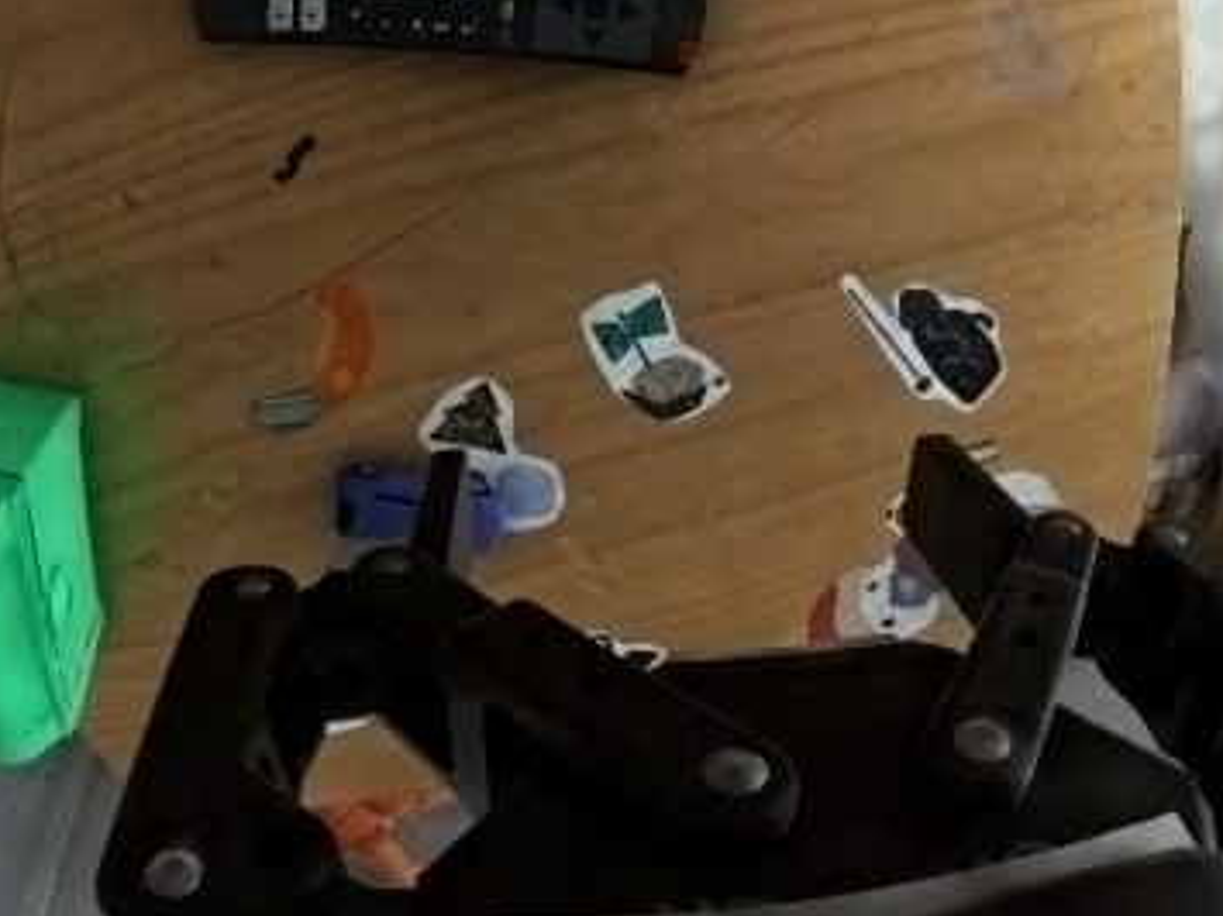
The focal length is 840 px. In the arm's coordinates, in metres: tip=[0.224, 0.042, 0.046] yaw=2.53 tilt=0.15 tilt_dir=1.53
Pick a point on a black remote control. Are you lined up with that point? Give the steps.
Black remote control: at (521, 15)
Spot straight below the gripper: (605, 237)
Gap right in the image ≈ -0.026 m
Gap up in the image ≈ 0.077 m
Image right, in the arm's axes = (cos(yaw), sin(yaw)) = (cos(2.53), sin(2.53)) = (-0.819, 0.574)
Image up, in the arm's axes = (-sin(yaw), cos(yaw)) = (-0.574, -0.819)
Move = gap right * image right + gap up * image up = -0.026 * (-0.819, 0.574) + 0.077 * (-0.574, -0.819) = (-0.023, -0.078) m
Goal = tip + move = (0.224, 0.042) + (-0.023, -0.078) = (0.201, -0.036) m
Length of the move = sqrt((-0.023)^2 + (-0.078)^2) = 0.081 m
Lined up (within 0.02 m)? 0.081 >= 0.02, so no
